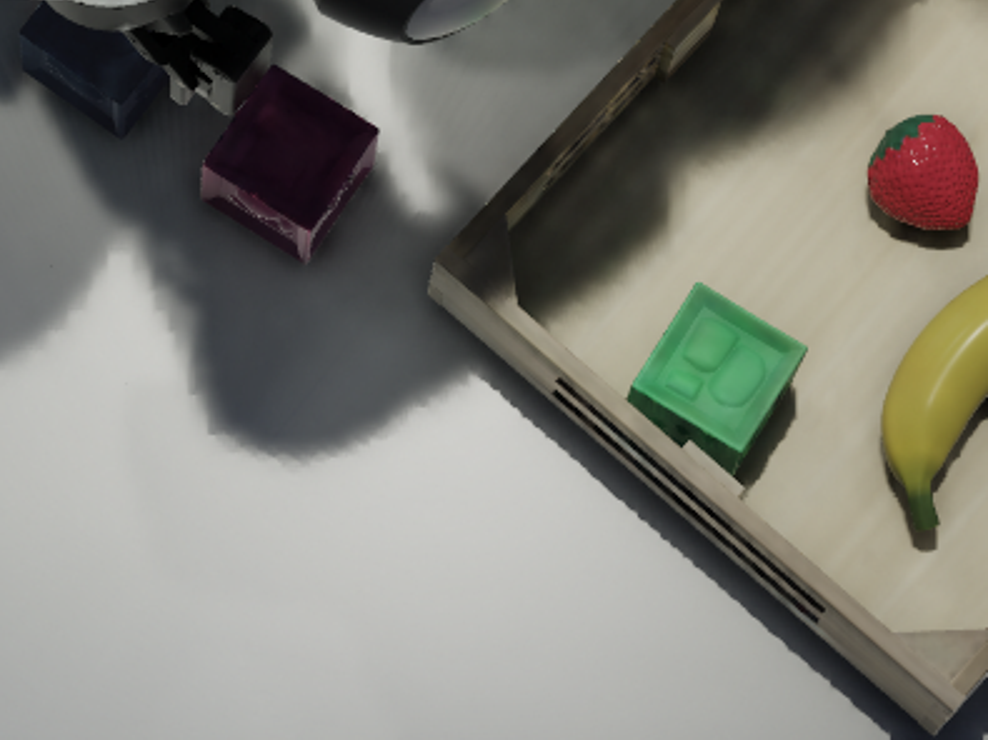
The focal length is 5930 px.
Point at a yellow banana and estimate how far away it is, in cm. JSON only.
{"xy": [914, 456], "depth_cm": 245.3}
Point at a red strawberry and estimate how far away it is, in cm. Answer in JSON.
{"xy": [926, 183], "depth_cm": 247.5}
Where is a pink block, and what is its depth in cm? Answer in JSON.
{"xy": [296, 196], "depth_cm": 246.0}
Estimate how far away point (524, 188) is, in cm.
245.8
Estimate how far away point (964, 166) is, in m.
2.481
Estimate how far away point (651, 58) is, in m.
2.480
